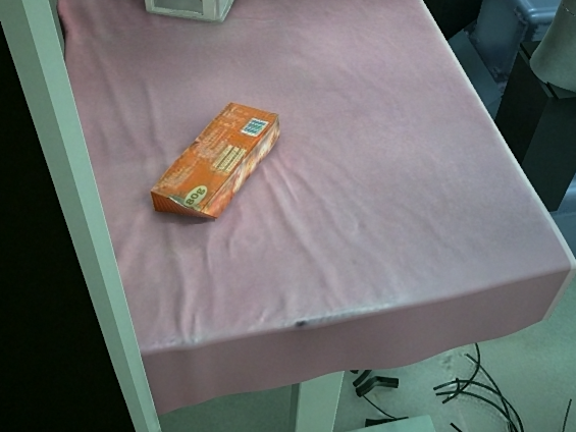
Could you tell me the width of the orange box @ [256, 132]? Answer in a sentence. Edge to edge, the orange box @ [256, 132] spans 9.9 cm.
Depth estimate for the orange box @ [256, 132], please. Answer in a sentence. The range from the camera to the orange box @ [256, 132] is 107.3 cm.
